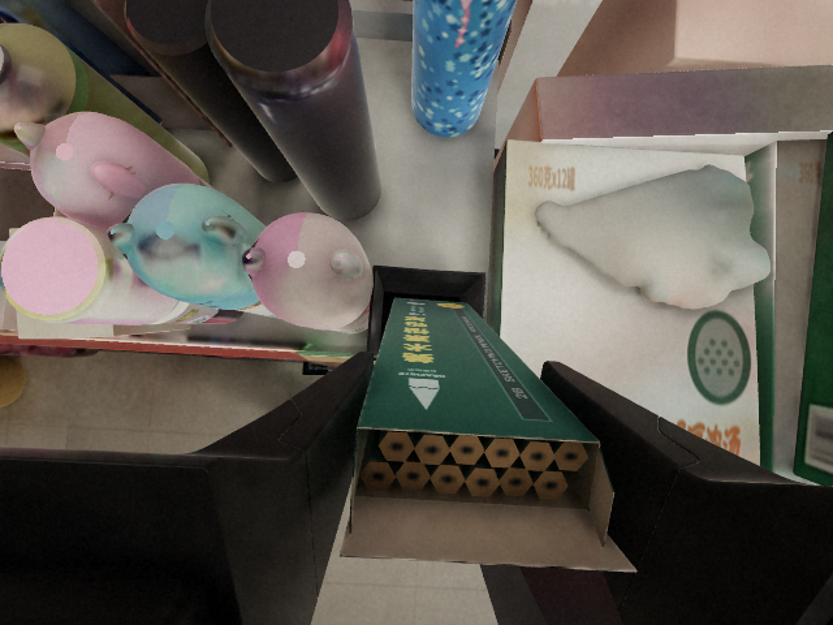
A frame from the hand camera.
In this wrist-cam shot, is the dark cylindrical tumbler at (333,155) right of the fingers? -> no
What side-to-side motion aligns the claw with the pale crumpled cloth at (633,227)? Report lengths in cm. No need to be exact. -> Looks like 14 centimeters right.
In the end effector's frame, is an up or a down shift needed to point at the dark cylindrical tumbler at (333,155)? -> It's up.
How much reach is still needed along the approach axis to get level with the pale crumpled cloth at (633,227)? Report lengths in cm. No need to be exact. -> I'd say 18 centimeters.
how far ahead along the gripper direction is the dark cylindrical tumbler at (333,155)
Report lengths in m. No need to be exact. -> 0.14 meters more.
